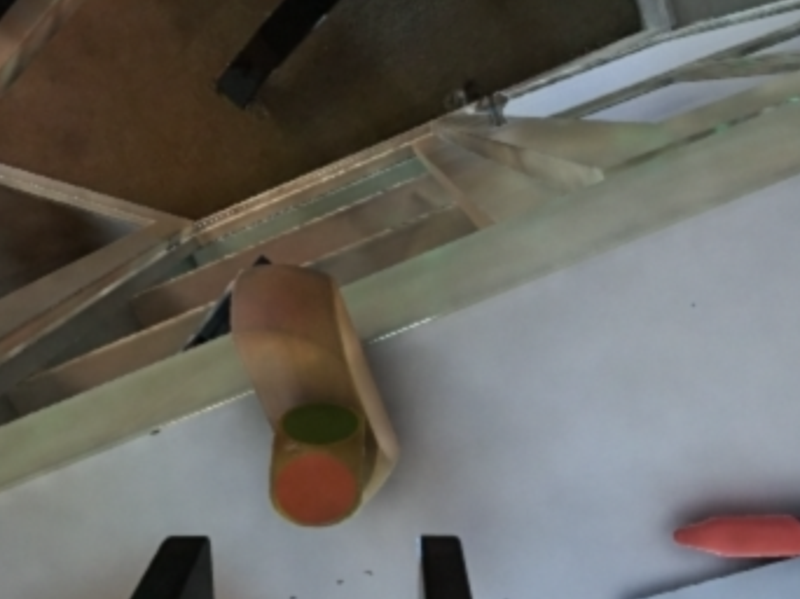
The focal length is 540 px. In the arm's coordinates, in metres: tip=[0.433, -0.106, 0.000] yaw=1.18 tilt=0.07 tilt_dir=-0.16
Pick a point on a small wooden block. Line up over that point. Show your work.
Small wooden block: at (326, 434)
Where the gripper would land: (324, 509)
Offset right in the image ~ 0.001 m
Offset up in the image ~ 0.014 m
Image right, in the arm's axes = (cos(yaw), sin(yaw)) = (cos(1.18), sin(1.18)) = (0.381, 0.925)
Image up, in the arm's axes = (-sin(yaw), cos(yaw)) = (-0.925, 0.381)
Move = offset right * image right + offset up * image up = 0.001 * (0.381, 0.925) + 0.014 * (-0.925, 0.381) = (-0.013, 0.006) m
Goal = tip + move = (0.433, -0.106) + (-0.013, 0.006) = (0.420, -0.100) m
Length of the move = sqrt((-0.013)**2 + 0.006**2) = 0.014 m
Already lined up (within 0.02 m)? 0.014 < 0.02, so yes
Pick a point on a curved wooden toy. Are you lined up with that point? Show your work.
Curved wooden toy: at (291, 324)
Where the gripper would land: (324, 509)
Offset right in the image ~ -0.009 m
Offset up in the image ~ 0.032 m
Image right, in the arm's axes = (cos(yaw), sin(yaw)) = (cos(1.18), sin(1.18)) = (0.381, 0.925)
Image up, in the arm's axes = (-sin(yaw), cos(yaw)) = (-0.925, 0.381)
Move = offset right * image right + offset up * image up = -0.009 * (0.381, 0.925) + 0.032 * (-0.925, 0.381) = (-0.033, 0.004) m
Goal = tip + move = (0.433, -0.106) + (-0.033, 0.004) = (0.400, -0.102) m
Length of the move = sqrt((-0.033)**2 + 0.004**2) = 0.033 m
Lined up (within 0.02 m)? 0.033 >= 0.02, so no
